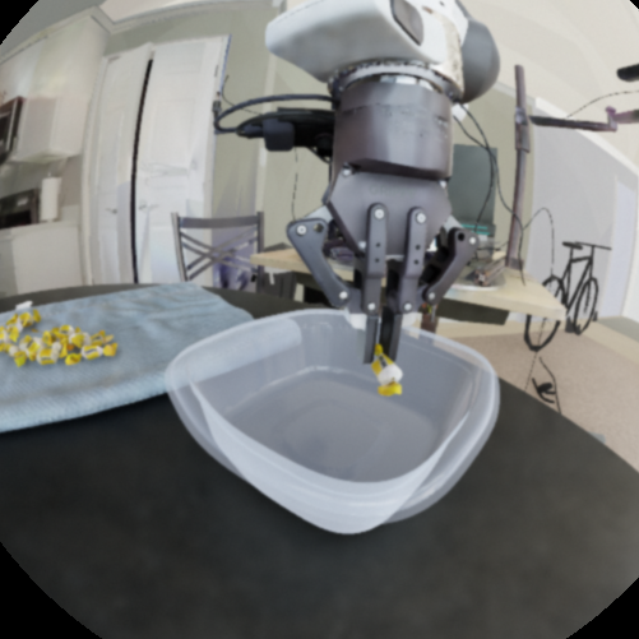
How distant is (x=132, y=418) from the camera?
0.167 metres

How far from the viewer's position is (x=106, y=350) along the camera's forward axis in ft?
0.725

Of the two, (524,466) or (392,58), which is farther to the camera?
(524,466)

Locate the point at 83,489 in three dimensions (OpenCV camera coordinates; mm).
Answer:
(-132, 98, 103)

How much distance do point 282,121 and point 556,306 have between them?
49.2 centimetres

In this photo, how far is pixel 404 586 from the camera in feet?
0.265

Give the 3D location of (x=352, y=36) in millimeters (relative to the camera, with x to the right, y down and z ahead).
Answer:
(12, -118, 78)

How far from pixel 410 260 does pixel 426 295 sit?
0.029m

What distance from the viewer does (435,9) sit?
7.9cm

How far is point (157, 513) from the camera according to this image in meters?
0.106

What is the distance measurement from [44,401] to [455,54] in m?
0.356

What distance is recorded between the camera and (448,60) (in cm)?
9.6

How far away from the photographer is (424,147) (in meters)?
0.120

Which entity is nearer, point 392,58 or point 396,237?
point 392,58

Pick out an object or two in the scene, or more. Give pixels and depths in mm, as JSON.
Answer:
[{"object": "chair", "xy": [177, 234], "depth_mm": 1029}, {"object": "sweet", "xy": [390, 373], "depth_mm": 176}, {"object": "clear plastic bowl", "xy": [290, 390], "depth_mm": 222}]

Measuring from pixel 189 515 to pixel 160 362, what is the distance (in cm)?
15.5

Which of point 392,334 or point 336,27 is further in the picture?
point 392,334

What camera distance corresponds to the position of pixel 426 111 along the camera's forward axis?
0.111m
